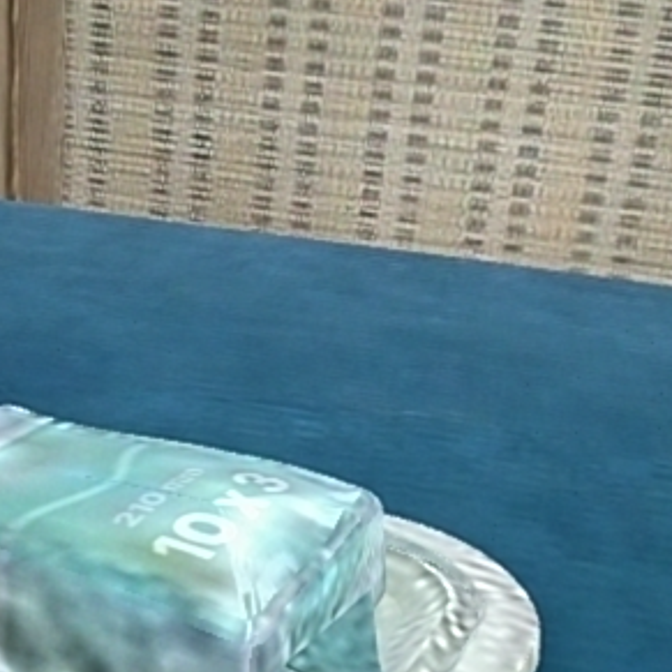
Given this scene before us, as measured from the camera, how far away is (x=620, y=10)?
65.0 cm

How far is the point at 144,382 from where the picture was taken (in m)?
0.277

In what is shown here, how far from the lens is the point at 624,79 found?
0.660 metres

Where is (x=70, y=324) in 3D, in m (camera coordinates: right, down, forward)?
(-0.072, -0.003, 0.312)

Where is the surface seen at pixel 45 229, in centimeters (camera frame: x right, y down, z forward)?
(-10.2, -3.7, 40.6)

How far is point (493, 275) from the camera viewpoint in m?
0.410

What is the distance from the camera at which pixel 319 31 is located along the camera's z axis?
26.38 inches

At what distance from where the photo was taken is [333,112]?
2.237 feet

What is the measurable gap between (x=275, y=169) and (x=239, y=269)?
320 millimetres

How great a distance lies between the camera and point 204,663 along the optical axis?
14.0 centimetres

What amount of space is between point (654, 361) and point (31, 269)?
0.618 feet

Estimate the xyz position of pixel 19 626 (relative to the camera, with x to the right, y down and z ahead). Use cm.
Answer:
(-4.2, 3.9, 14.9)

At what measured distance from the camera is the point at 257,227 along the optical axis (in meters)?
0.707

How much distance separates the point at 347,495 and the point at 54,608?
0.050 m

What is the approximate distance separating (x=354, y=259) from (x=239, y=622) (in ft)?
0.912

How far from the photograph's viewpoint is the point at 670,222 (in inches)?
26.76

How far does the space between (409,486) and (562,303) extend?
0.536 ft
